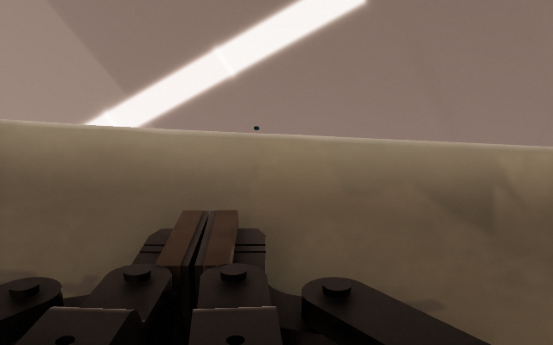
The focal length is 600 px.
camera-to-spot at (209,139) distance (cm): 21
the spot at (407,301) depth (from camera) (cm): 15
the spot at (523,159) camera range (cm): 20
